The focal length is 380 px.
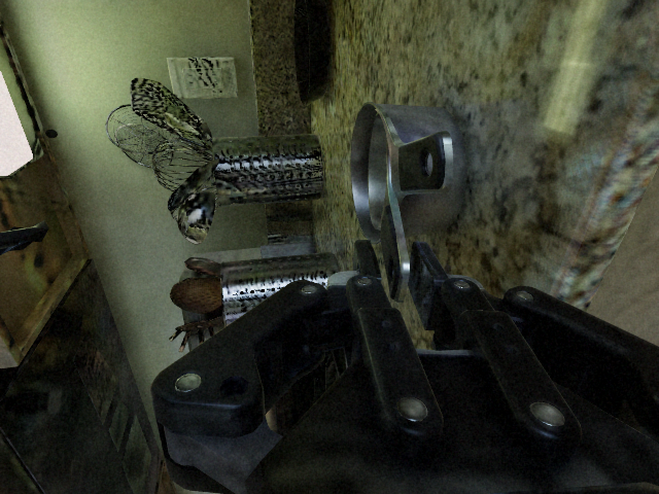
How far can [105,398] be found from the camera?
0.827 meters

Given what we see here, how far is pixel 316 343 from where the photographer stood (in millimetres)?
121

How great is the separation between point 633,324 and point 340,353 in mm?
428

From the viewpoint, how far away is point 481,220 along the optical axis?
0.202 metres

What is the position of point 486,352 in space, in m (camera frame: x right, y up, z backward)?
(0.036, -0.024, -0.087)

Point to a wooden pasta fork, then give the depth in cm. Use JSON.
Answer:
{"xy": [191, 327], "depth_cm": 65.1}

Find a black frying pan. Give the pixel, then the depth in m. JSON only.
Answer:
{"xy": [313, 71], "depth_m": 0.508}

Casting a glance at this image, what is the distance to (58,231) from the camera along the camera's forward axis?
0.737 metres

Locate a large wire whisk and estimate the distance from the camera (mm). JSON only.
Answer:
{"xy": [202, 151], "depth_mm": 654}

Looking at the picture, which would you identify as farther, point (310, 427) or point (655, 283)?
point (655, 283)

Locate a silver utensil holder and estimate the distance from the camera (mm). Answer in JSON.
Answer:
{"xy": [241, 192], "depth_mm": 632}

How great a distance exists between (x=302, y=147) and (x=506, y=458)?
23.97 inches

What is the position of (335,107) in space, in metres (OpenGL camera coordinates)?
(0.008, 0.191, -0.517)

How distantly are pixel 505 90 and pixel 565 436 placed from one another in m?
0.155

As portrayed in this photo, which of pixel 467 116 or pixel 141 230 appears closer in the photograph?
pixel 467 116

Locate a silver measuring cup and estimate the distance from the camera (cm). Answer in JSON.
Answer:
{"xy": [394, 243], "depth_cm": 16.8}

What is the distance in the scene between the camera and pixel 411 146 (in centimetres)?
15.8

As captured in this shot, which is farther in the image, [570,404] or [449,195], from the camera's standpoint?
[449,195]

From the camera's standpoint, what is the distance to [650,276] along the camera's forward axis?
0.192 meters

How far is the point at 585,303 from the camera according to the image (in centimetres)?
16.8

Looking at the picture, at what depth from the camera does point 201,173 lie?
0.543m

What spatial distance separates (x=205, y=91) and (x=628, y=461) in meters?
0.752
